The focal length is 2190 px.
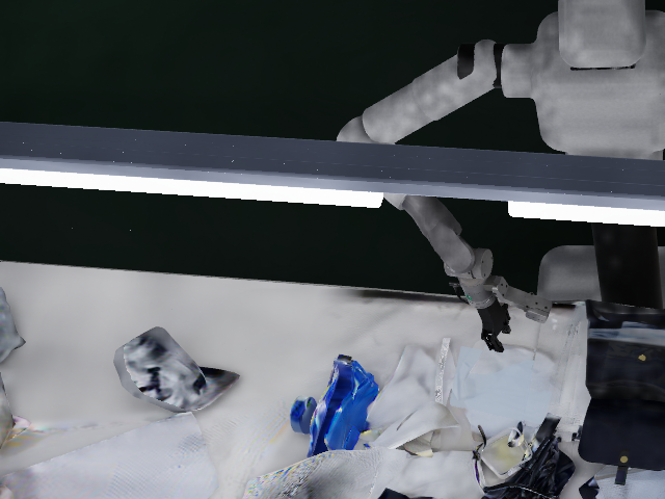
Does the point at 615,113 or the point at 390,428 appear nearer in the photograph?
the point at 615,113

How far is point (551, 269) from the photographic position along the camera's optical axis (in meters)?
5.033

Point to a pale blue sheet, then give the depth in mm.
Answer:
[494, 393], 4353 mm

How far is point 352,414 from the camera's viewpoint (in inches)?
171.26

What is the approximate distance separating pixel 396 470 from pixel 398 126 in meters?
0.671

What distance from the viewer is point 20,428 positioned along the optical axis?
14.812ft

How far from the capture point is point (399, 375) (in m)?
4.414

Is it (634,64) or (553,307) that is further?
(553,307)

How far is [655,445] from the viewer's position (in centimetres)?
415.3

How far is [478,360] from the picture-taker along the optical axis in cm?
440.9

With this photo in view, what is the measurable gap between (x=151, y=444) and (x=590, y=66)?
123.8 centimetres

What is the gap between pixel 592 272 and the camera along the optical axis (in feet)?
16.431

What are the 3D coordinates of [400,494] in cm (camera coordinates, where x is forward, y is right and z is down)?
(417.7, 13.0, 46.8)

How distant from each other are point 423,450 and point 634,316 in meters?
0.492

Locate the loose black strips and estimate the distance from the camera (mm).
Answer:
(554, 419), 4263 mm

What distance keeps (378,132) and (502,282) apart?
371 mm

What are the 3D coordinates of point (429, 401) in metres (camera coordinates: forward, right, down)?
(4.371, 0.194, 0.304)

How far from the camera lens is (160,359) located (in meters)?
4.449

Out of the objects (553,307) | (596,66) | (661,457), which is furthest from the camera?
(553,307)
